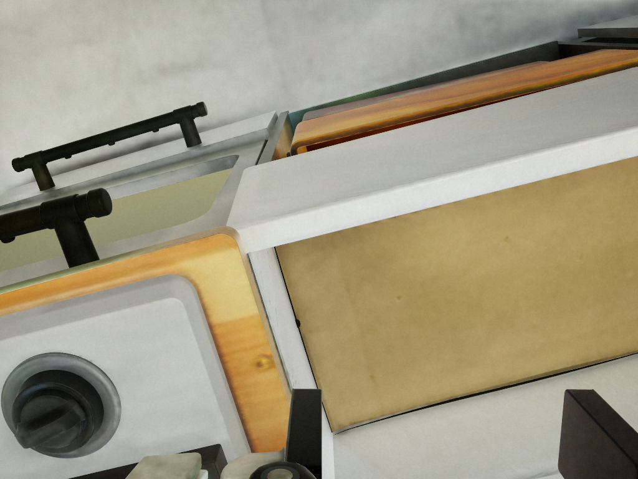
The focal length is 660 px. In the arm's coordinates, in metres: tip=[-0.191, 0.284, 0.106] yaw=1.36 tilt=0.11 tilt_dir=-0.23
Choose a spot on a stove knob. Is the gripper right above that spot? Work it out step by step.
Stove knob: pixel (60, 397)
Going straight down, the gripper lands at: (372, 210)
Offset right in the picture ≈ -0.134 m
Offset up in the picture ≈ -0.052 m
Picture right, in the arm's axes = (cos(yaw), sin(yaw)) = (cos(1.36), sin(1.36)) = (0.209, 0.978)
Picture up, in the arm's axes = (-sin(yaw), cos(yaw)) = (-0.978, 0.209)
Move = offset right × picture right + offset up × picture up = -0.134 × (0.209, 0.978) + (-0.052) × (-0.978, 0.209) = (0.023, -0.142) m
Goal = tip + move = (-0.191, 0.284) + (0.023, -0.142) = (-0.168, 0.142) m
Length of the move = √(0.023² + (-0.142)²) = 0.144 m
Lined up (within 0.02 m)? 0.144 ≥ 0.02, so no
